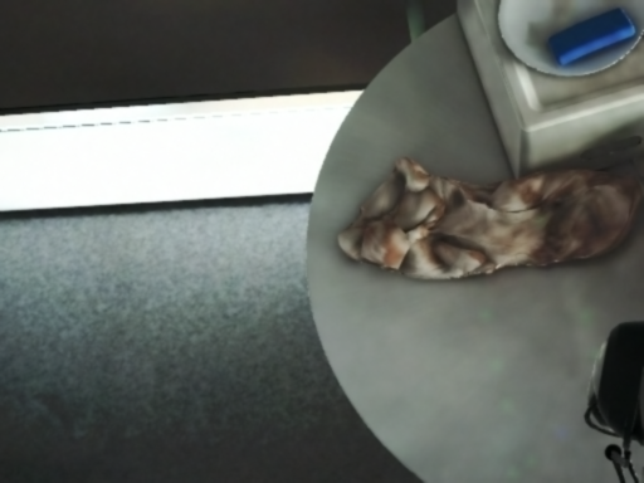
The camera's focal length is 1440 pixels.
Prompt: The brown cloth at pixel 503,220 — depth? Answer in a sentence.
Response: In this image, the depth of the brown cloth at pixel 503,220 is roughly 2.20 m.

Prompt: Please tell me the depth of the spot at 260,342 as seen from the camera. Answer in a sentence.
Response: Looking through the camera, the spot at 260,342 is about 3.04 m away.

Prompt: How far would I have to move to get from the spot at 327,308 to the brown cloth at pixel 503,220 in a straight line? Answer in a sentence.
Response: The direct distance between the spot at 327,308 and the brown cloth at pixel 503,220 works out to 0.30 m.

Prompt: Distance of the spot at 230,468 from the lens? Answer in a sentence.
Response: In camera coordinates, the spot at 230,468 has a depth of 2.92 m.

